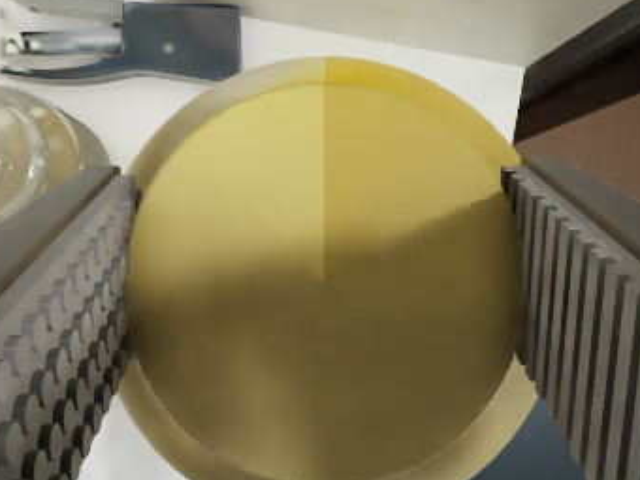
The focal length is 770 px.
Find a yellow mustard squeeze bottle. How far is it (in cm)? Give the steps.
Location: (294, 290)
Endpoints: (122, 291), (522, 291)
Size in the image = 522 − 122 = 400 px
Physical size ≈ 4.9 cm
Depth = focal length × physical size ÷ size in the image = 770 × 4.9 ÷ 400 = 9.4 cm
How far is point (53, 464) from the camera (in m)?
0.069
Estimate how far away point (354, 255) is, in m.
0.094
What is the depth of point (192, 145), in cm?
9.6
